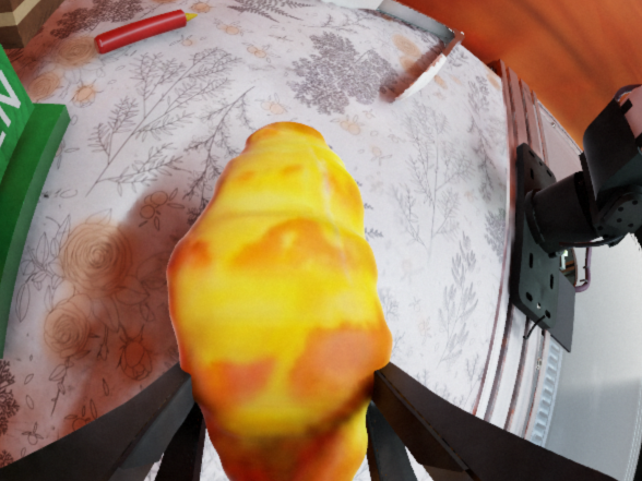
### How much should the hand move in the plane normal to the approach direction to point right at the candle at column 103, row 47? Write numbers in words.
left thirteen centimetres, up thirteen centimetres

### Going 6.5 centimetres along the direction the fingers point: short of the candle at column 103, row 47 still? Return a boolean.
true

